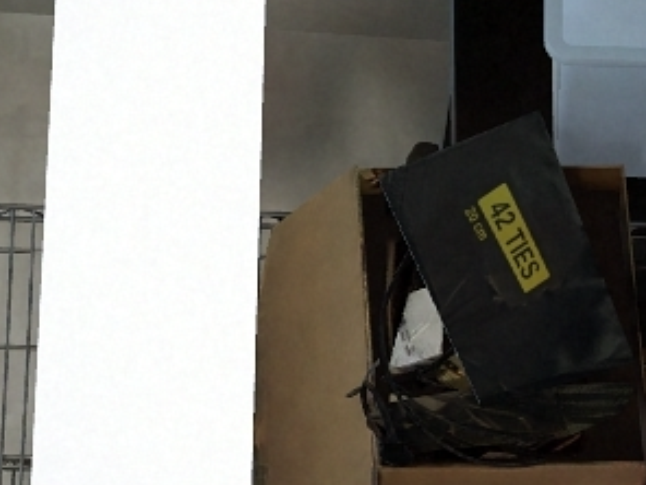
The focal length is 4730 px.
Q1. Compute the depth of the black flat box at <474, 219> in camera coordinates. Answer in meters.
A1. roughly 4.33 m

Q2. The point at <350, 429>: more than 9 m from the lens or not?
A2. nope

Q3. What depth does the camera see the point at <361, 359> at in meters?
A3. roughly 4.32 m

